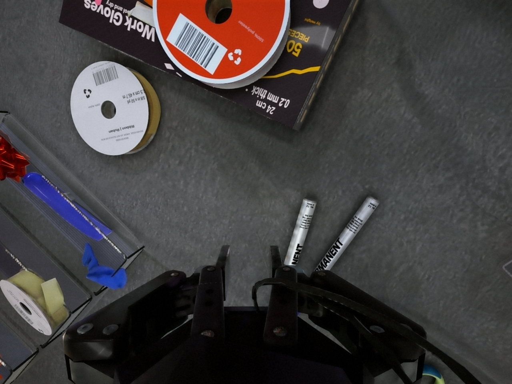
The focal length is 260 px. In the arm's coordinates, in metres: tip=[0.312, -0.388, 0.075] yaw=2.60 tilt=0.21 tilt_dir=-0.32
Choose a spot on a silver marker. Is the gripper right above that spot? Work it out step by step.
Silver marker: pixel (306, 216)
Where the gripper would land: (271, 216)
Error right in the image ≈ 0.038 m
Error up in the image ≈ 0.007 m
Image right, in the arm's axes = (cos(yaw), sin(yaw)) = (cos(2.60), sin(2.60)) = (-0.857, 0.516)
Image up, in the arm's axes = (-sin(yaw), cos(yaw)) = (-0.516, -0.857)
Move = error right × image right + error up × image up = 0.038 × (-0.857, 0.516) + 0.007 × (-0.516, -0.857) = (-0.036, 0.014) m
Goal = tip + move = (0.312, -0.388) + (-0.036, 0.014) = (0.276, -0.374) m
Distance to move = √((-0.036)² + 0.014²) = 0.039 m
Lined up (within 0.02 m)? 0.039 ≥ 0.02, so no
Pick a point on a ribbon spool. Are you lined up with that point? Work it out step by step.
Ribbon spool: pixel (129, 95)
Where the gripper would land: (271, 216)
Error right in the image ≈ -0.152 m
Error up in the image ≈ 0.133 m
Image right, in the arm's axes = (cos(yaw), sin(yaw)) = (cos(2.60), sin(2.60)) = (-0.857, 0.516)
Image up, in the arm's axes = (-sin(yaw), cos(yaw)) = (-0.516, -0.857)
Move = error right × image right + error up × image up = -0.152 × (-0.857, 0.516) + 0.133 × (-0.516, -0.857) = (0.062, -0.192) m
Goal = tip + move = (0.312, -0.388) + (0.062, -0.192) = (0.374, -0.580) m
Distance to move = √(0.062² + (-0.192)²) = 0.202 m
Lined up (within 0.02 m)? 0.202 ≥ 0.02, so no
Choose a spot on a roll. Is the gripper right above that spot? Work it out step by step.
Roll: pixel (28, 302)
Where the gripper would land: (271, 216)
Error right in the image ≈ -0.252 m
Error up in the image ≈ -0.086 m
Image right, in the arm's axes = (cos(yaw), sin(yaw)) = (cos(2.60), sin(2.60)) = (-0.857, 0.516)
Image up, in the arm's axes = (-sin(yaw), cos(yaw)) = (-0.516, -0.857)
Move = error right × image right + error up × image up = -0.252 × (-0.857, 0.516) + (-0.086) × (-0.516, -0.857) = (0.260, -0.056) m
Goal = tip + move = (0.312, -0.388) + (0.260, -0.056) = (0.572, -0.444) m
Distance to move = √(0.260² + (-0.056)²) = 0.266 m
Lined up (within 0.02 m)? 0.266 ≥ 0.02, so no
